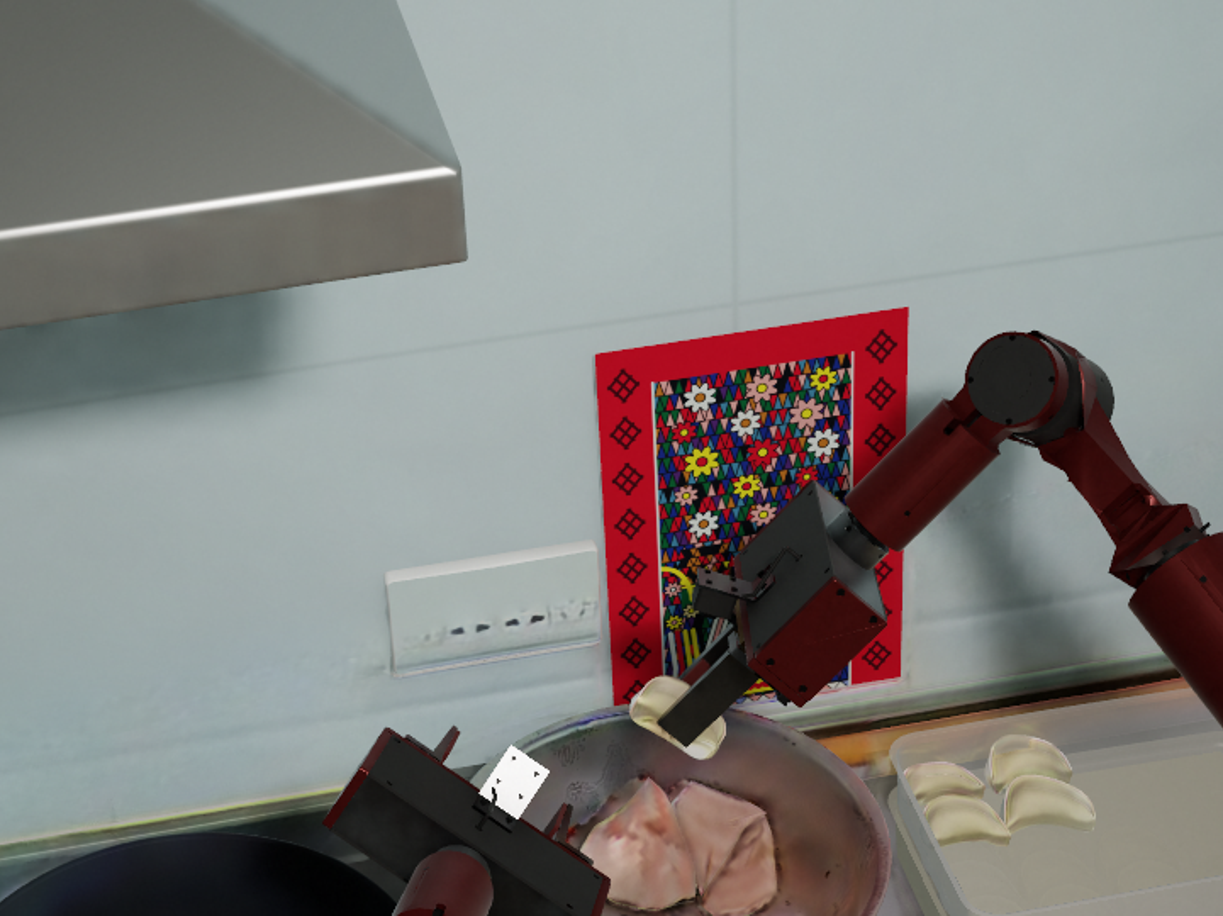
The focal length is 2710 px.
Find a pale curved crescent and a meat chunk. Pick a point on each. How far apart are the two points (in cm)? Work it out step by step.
Pale curved crescent: pixel (1020, 813), depth ≈ 192.1 cm
Meat chunk: pixel (621, 847), depth ≈ 194.7 cm
Gap across the image ≈ 28.2 cm
Depth gap = 194.7 - 192.1 = 2.6 cm
Distance = √(gap across the image² + depth gap²) = √(28.2² + 2.6²) = 28.3 cm
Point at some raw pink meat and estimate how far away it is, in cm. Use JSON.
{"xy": [750, 852], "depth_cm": 195.6}
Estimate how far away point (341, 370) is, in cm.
184.7
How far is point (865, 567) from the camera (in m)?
1.618
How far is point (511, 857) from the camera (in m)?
1.530
